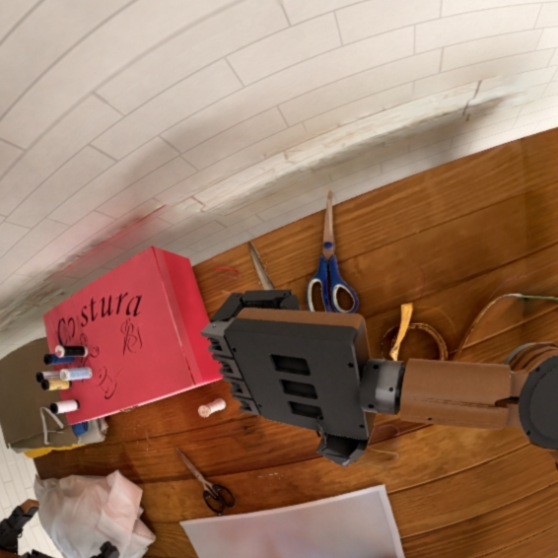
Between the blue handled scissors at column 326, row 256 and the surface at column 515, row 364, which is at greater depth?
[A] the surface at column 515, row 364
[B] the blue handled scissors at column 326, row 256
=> B
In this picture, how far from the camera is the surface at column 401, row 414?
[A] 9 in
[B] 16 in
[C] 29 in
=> A
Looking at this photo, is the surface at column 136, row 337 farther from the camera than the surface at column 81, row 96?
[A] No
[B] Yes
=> B
